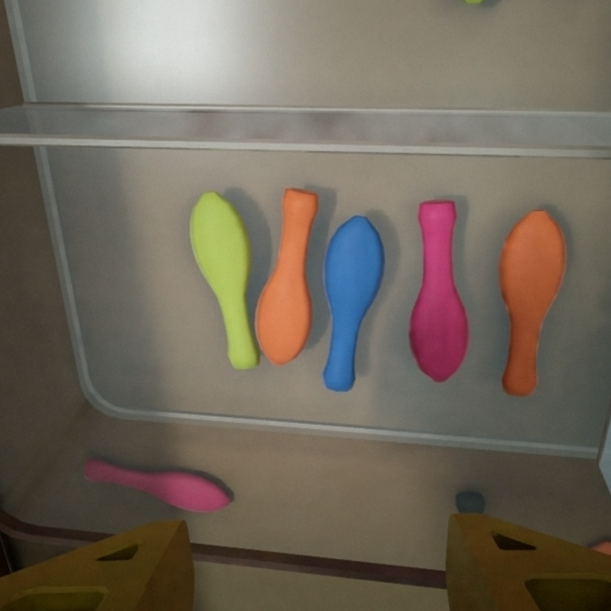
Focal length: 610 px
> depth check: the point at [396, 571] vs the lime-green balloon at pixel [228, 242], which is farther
lime-green balloon at pixel [228, 242]
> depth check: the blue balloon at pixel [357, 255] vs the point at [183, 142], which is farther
blue balloon at pixel [357, 255]
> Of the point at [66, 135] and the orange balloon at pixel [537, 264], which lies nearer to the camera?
point at [66, 135]
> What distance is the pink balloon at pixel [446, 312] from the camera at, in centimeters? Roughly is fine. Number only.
15
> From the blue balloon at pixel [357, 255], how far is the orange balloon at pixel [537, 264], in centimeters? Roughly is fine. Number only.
4
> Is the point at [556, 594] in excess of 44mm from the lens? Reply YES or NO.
YES.
